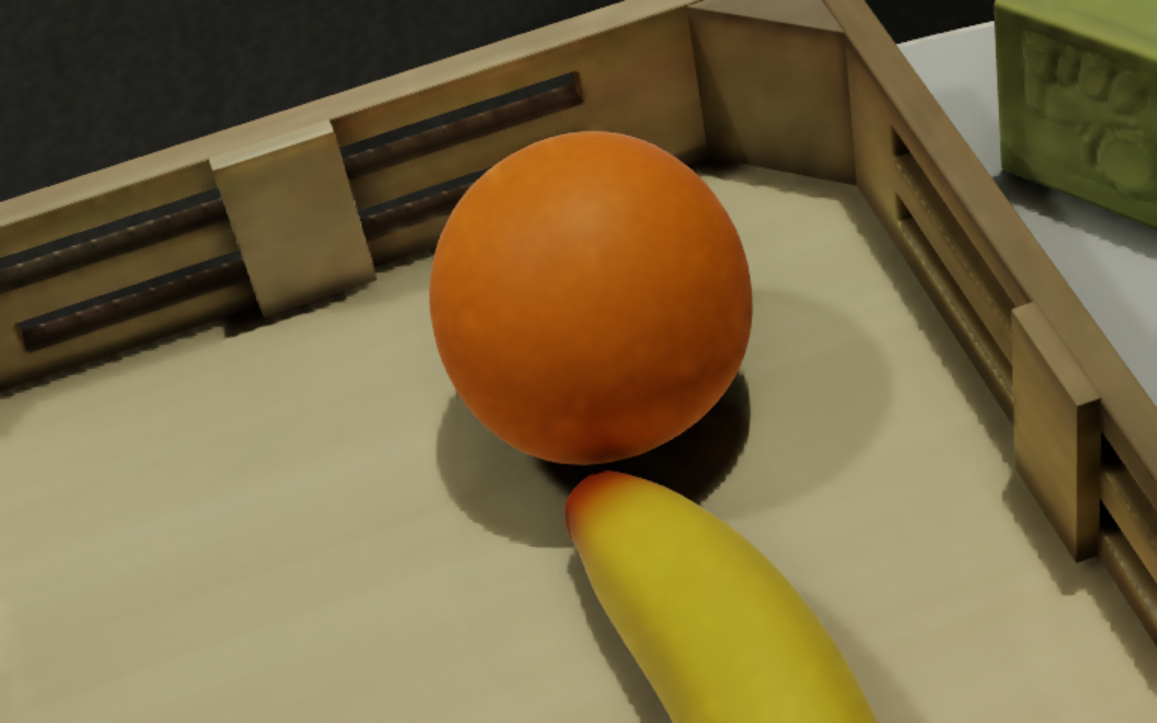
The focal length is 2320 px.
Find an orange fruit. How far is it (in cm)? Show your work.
Position in the image: (616, 232)
Endpoints: (516, 152), (662, 444)
Size in pixels = √((662 - 516)² + (444 - 152)²) = 326 px
Actual size ≈ 7.0 cm
Distance = focal length × actual size / size in pixels = 2320 × 7.0 / 326 = 49.8 cm
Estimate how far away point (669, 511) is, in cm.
47.2
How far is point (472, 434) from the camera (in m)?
0.536
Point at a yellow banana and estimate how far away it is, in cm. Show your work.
Position in the image: (650, 544)
Endpoints: (635, 658), (779, 570)
Size in pixels = √((779 - 635)² + (658 - 570)²) = 169 px
Actual size ≈ 3.4 cm
Distance = focal length × actual size / size in pixels = 2320 × 3.4 / 169 = 46.7 cm
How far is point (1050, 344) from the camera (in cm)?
46.2
